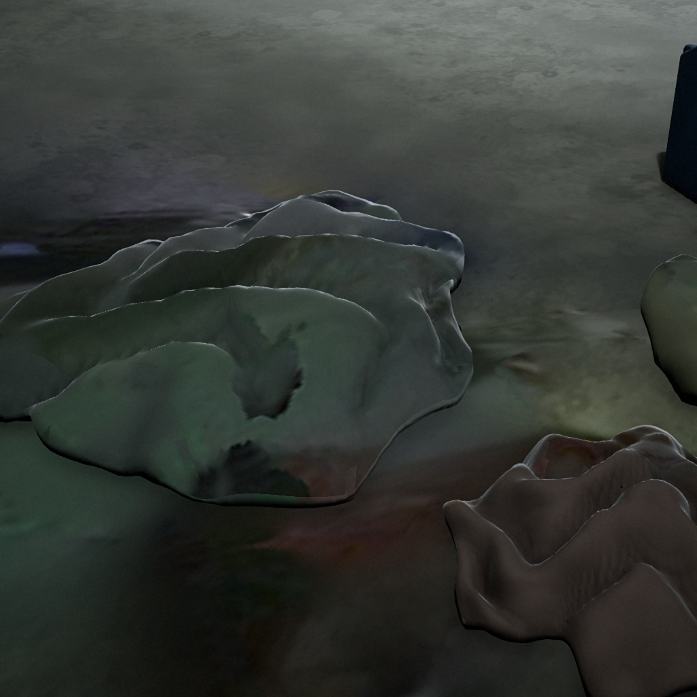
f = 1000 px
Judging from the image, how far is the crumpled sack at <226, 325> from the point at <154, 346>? About 47 millimeters.
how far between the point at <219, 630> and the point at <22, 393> My estimate is 224 millimeters.
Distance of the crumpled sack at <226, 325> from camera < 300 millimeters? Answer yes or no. No.
